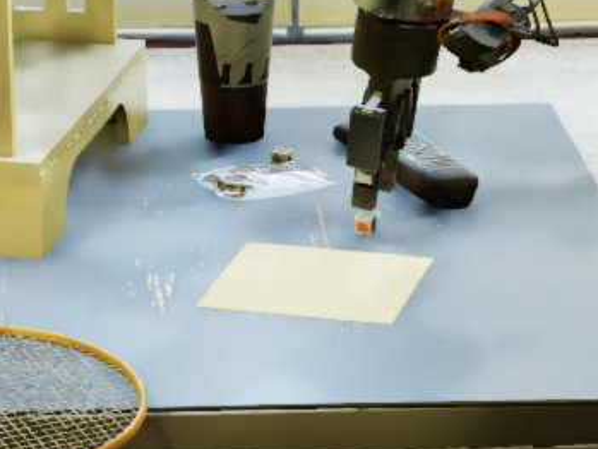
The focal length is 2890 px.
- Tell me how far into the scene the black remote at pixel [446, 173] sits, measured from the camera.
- Roughly 2.63 m
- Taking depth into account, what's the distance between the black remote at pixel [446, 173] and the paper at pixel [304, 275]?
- Roughly 0.23 m
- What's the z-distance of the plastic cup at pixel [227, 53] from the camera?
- Roughly 2.78 m
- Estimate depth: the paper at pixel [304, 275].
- Roughly 2.46 m
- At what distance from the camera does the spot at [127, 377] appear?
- Roughly 2.22 m
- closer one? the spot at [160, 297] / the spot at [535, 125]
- The spot at [160, 297]
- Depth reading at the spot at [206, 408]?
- Roughly 2.19 m
